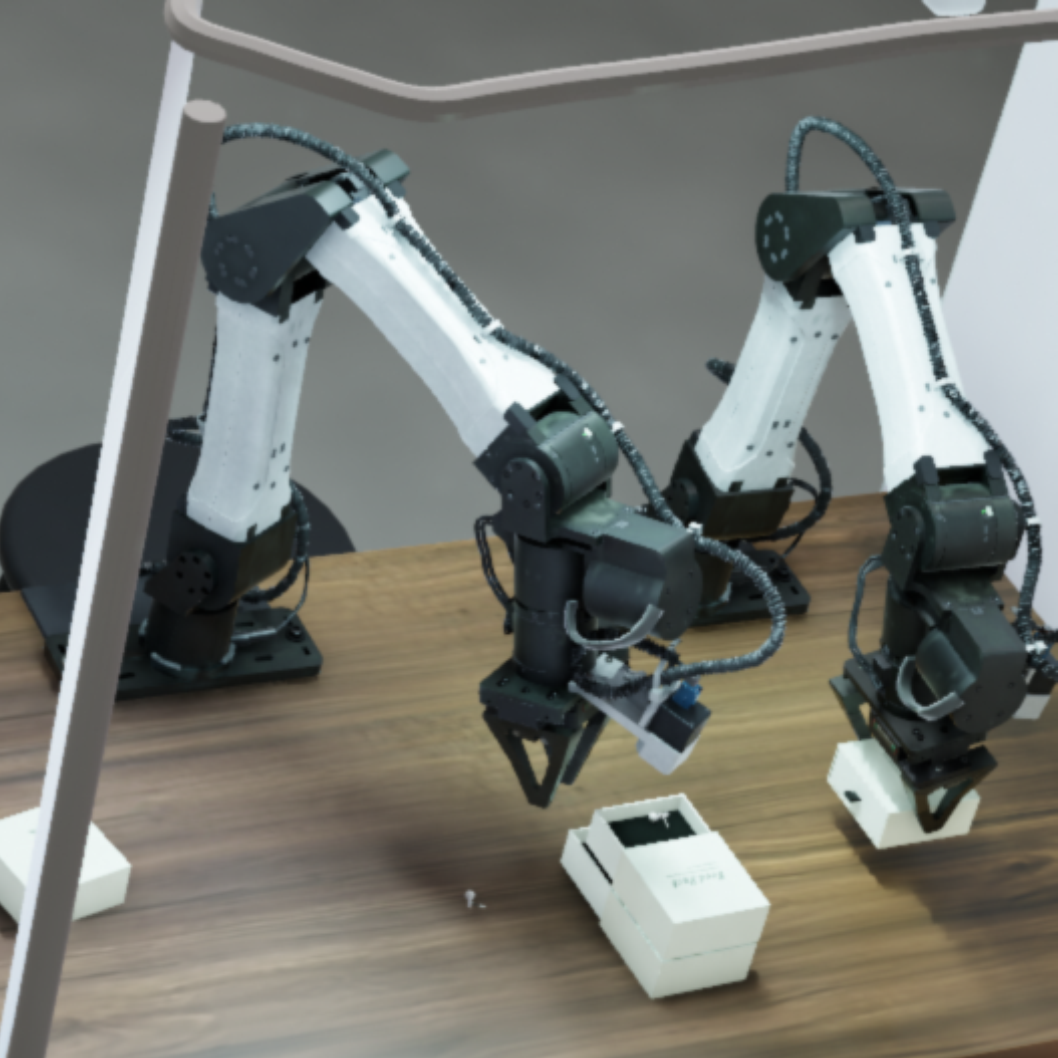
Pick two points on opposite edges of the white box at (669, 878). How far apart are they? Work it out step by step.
Physical span ≈ 8.6 cm
Endpoints: (627, 909), (724, 841)
Span in pixels = √((724 − 627)² + (909 − 841)²) = 118 px
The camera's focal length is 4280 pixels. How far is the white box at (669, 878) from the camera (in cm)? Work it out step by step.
Distance from the camera = focal length × physical span / span in pixels = 4280 × 8.6 / 118 = 311.9 cm
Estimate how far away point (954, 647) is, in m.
2.917
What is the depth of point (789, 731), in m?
3.217
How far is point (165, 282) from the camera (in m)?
2.145
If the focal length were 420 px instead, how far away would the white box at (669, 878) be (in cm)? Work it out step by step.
Distance from the camera = focal length × physical span / span in pixels = 420 × 8.6 / 118 = 30.6 cm
